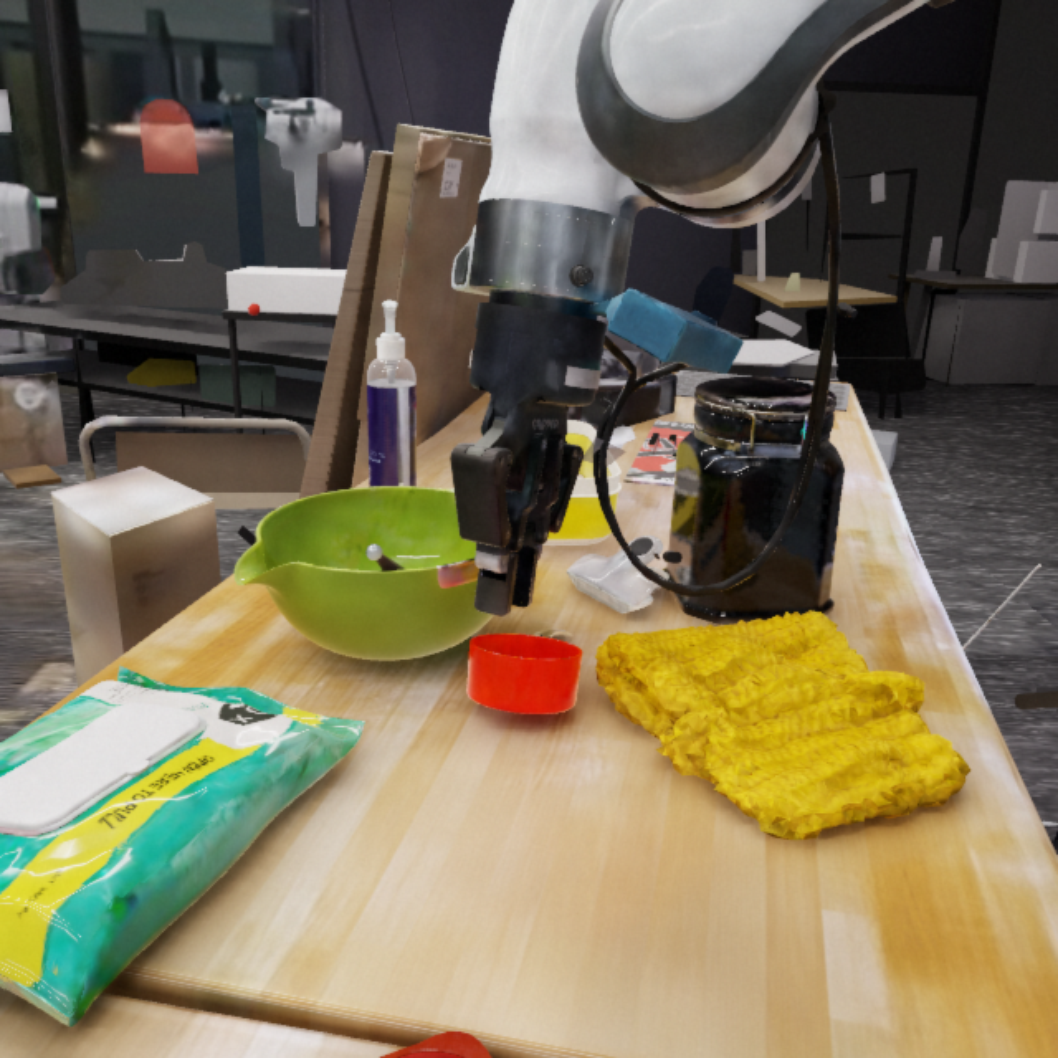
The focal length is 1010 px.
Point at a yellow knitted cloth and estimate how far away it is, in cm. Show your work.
Pixel: (774, 734)
Edges: (663, 629), (916, 808)
Span in the image = √((916 - 663)² + (808 - 629)²) = 310 px
Physical span ≈ 19.4 cm
Depth = focal length · physical span / span in the image = 1010 · 19.4 / 310 = 63.2 cm
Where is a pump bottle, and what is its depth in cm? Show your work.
Pixel: (392, 362)
Edges: (366, 394), (416, 394)
Span in the image = 416 - 366 = 50 px
Physical span ≈ 4.8 cm
Depth = focal length · physical span / span in the image = 1010 · 4.8 / 50 = 97.0 cm
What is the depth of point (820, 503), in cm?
77.1
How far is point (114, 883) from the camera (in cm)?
42.9
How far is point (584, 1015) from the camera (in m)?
0.419
